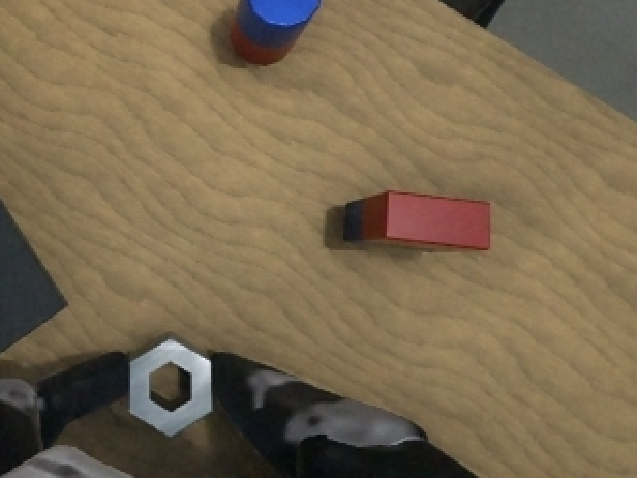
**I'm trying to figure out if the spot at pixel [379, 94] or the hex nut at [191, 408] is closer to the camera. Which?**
the hex nut at [191, 408]

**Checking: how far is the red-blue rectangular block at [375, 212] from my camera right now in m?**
0.159 metres

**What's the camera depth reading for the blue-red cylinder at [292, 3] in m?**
0.148 metres

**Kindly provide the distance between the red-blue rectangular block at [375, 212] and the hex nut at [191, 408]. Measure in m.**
0.069 metres

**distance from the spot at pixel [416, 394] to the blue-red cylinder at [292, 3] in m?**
0.115 metres

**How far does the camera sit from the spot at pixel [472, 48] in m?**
0.197 metres

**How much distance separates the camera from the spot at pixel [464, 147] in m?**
0.195 metres

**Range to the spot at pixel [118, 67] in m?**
0.166 metres

